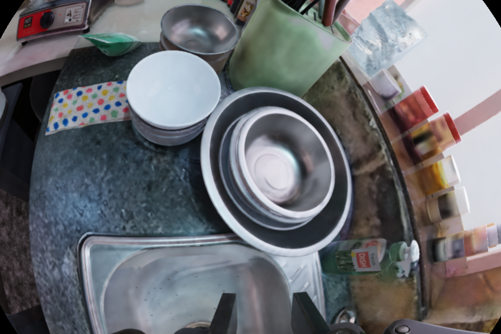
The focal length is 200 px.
Prompt: Which is closer to the gripper's jaws: the seasoning jar near (443, 175), or the surface at (127, 176)?
(a) the surface at (127, 176) (b) the seasoning jar near (443, 175)
Response: (a)

Prompt: Robot, how far forward along the gripper's axis is the nested steel bowls near (267, 147) from your fingertips?
(a) 25.1 cm (b) 54.0 cm (c) 116.4 cm
Response: (a)

Prompt: How much lateral travel brings the tool tip in line with the nested steel bowls near (267, 147), in centimeters?
Response: Right 1.9 cm.

Prompt: What's the camera's distance to the green dish soap bottle near (338, 262)?
(a) 30.5 cm (b) 64.0 cm
Response: (a)

Prompt: In gripper-forward terms, how far away is the surface at (84, 312) from the tips?
(a) 20.9 cm (b) 10.0 cm
Response: (b)

Prompt: How much lateral travel brings the tool tip in line with the green dish soap bottle near (338, 262)?
(a) right 14.7 cm (b) left 14.7 cm
Response: (a)

Prompt: For alignment with the surface at (319, 277), what lateral step should the arm take?
(a) right 12.5 cm (b) left 12.5 cm
Response: (a)

